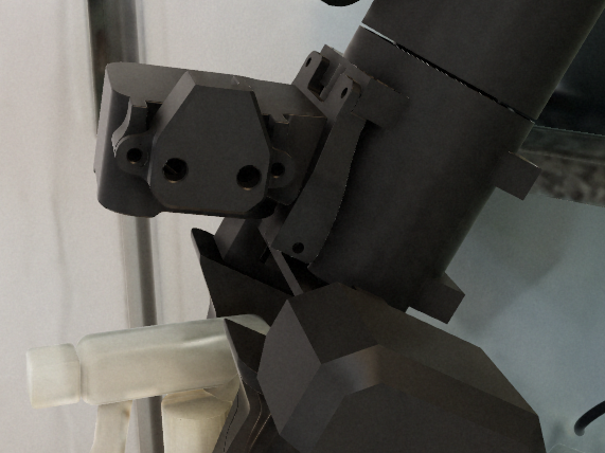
- What depth does the camera see pixel [132, 15] at?
- 29.0 in
- What's the straight distance from pixel [497, 160] over to pixel [298, 158]?
- 2.2 in
- Can you tell how far pixel [497, 160] is from the camera?
- 11.4 in
- If you stretched a string from pixel [172, 76] straight to pixel [118, 367], how long would it be?
- 3.4 in
